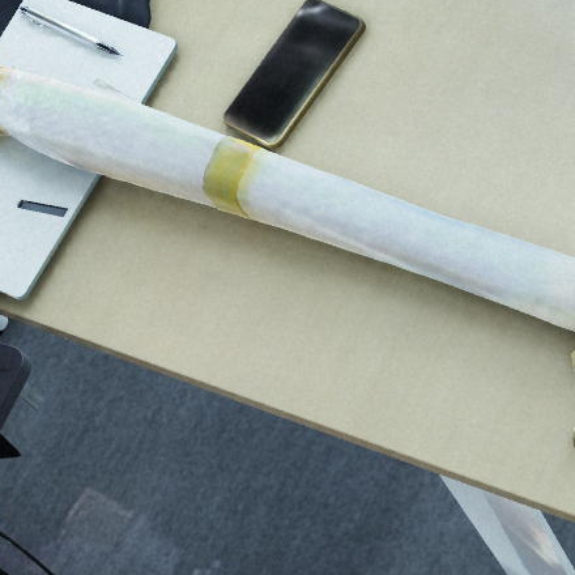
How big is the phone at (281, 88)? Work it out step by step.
True size ≈ 15.0 cm
Endpoints: (247, 137), (339, 9)
Size in the image = √((339 − 247)² + (137 − 9)²) = 158 px
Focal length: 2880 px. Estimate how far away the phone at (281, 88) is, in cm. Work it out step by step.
Distance = focal length × true size / size in the image = 2880 × 15.0 / 158 = 273.4 cm
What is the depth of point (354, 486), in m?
3.327
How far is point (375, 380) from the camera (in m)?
2.524
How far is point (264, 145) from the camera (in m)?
2.707
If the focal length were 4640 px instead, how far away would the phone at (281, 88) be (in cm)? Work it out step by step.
Distance = focal length × true size / size in the image = 4640 × 15.0 / 158 = 440.5 cm
